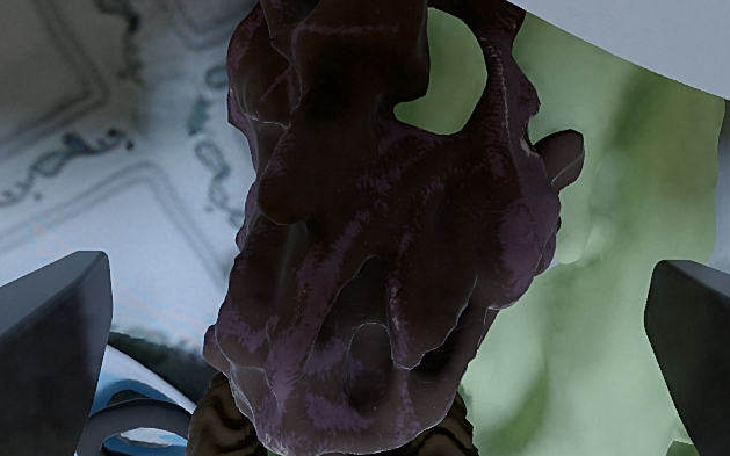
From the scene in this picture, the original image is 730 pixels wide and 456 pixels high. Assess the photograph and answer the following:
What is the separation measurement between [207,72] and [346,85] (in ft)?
0.13

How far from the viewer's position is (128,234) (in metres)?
0.15

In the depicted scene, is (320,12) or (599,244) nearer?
(320,12)

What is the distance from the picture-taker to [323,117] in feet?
0.34

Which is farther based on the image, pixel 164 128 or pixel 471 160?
pixel 164 128

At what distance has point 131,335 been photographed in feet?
0.53

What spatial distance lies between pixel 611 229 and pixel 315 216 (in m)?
0.07

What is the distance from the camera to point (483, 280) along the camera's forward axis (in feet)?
0.37

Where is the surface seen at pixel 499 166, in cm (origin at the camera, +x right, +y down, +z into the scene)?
(1.8, -0.9, 11.5)

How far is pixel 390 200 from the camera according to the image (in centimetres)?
10.4

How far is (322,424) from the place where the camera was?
10.2cm

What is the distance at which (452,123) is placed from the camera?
115 millimetres

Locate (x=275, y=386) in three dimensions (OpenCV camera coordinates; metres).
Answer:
(-0.011, 0.020, 0.099)

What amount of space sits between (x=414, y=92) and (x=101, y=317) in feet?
0.17

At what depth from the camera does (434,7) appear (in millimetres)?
119

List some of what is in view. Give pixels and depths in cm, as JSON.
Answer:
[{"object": "dark crumpled cloth", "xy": [330, 373], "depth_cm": 10.5}]

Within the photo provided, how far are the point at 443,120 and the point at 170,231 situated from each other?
2.42 inches
